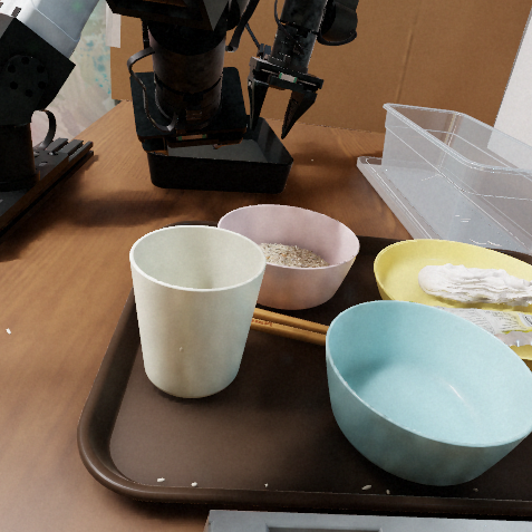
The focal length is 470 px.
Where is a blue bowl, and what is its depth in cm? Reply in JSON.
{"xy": [387, 400], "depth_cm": 29.8}
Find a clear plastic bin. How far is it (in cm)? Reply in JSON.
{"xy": [443, 165], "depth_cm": 52.7}
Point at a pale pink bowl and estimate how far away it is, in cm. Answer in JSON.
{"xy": [294, 225], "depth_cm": 44.9}
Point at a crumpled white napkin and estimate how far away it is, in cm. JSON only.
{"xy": [515, 291], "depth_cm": 40.8}
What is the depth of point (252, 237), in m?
0.442
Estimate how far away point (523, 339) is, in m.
0.357
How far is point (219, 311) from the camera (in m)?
0.245
